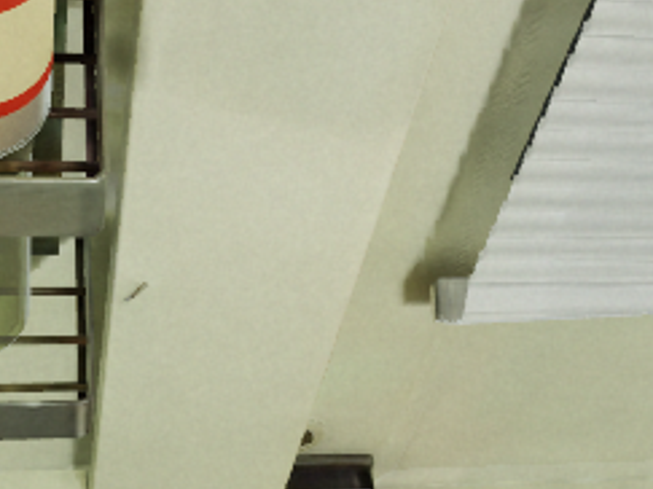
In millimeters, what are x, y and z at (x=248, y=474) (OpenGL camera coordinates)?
(-34, -102, -720)

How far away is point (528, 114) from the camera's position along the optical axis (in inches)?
28.90

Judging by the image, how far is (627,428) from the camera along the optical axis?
3.491ft

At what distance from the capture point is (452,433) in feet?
3.425

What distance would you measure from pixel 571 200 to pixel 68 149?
27.8cm

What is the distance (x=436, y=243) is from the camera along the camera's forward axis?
823mm

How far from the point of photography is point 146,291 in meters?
0.576

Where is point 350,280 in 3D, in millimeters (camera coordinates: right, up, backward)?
(9, -13, -582)

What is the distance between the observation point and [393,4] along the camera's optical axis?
0.453 metres

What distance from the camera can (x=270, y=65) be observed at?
0.472 meters

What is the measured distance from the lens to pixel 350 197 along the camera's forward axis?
1.757 ft

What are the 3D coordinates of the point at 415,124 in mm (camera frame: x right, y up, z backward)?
(41, 55, -734)

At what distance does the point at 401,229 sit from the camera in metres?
0.809
